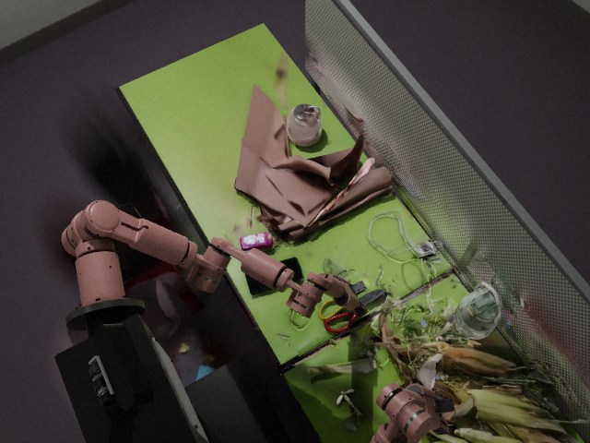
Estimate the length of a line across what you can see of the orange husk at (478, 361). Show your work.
True size ≈ 6.3 cm
Endpoints: (477, 374), (479, 350)
Size in pixels = sqrt((479 - 477)^2 + (374 - 350)^2) = 24 px
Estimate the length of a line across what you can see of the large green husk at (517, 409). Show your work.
True size ≈ 6.6 cm
Endpoints: (514, 425), (519, 399)
Size in pixels = sqrt((519 - 514)^2 + (425 - 399)^2) = 26 px
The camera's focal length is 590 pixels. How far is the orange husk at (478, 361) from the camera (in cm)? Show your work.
Depth = focal length * true size / size in pixels = 590 * 6.3 / 24 = 154.9 cm
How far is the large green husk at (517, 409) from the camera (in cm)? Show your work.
Depth = focal length * true size / size in pixels = 590 * 6.6 / 26 = 149.8 cm
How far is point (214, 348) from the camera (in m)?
2.546
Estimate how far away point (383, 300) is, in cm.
174.6
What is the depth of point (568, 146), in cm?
299.6
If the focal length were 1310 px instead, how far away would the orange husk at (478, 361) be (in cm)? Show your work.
Depth = focal length * true size / size in pixels = 1310 * 6.3 / 24 = 343.9 cm
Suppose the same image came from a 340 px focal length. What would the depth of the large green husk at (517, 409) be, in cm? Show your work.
Depth = focal length * true size / size in pixels = 340 * 6.6 / 26 = 86.3 cm
